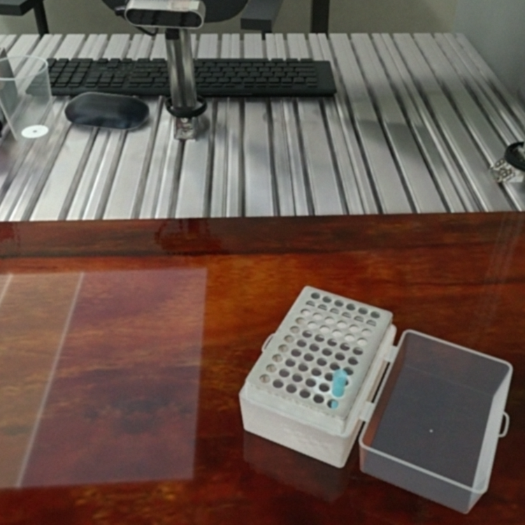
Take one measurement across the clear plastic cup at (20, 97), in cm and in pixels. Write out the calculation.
Real size ≈ 11.2 cm
Opposite edges: (15, 55), (26, 143)
Apparent size = √((26 - 15)² + (143 - 55)²) = 89 px
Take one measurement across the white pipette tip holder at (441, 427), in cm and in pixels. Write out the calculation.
Real size ≈ 18.5 cm
Opposite edges: (262, 348), (496, 443)
Apparent size = √((496 - 262)² + (443 - 348)²) = 253 px
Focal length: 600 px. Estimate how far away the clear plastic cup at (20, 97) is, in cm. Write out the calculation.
Distance from the camera = focal length × real size / apparent size = 600 × 11.2 / 89 = 75.5 cm
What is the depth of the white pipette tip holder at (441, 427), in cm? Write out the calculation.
Distance from the camera = focal length × real size / apparent size = 600 × 18.5 / 253 = 43.9 cm
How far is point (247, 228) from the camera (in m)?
0.67
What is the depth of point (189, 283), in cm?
59.5
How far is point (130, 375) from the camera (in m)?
0.51
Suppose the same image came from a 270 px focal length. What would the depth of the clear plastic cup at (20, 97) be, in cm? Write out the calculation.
Distance from the camera = focal length × real size / apparent size = 270 × 11.2 / 89 = 34.0 cm
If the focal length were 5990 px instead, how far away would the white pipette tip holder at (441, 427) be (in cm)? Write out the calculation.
Distance from the camera = focal length × real size / apparent size = 5990 × 18.5 / 253 = 438.0 cm
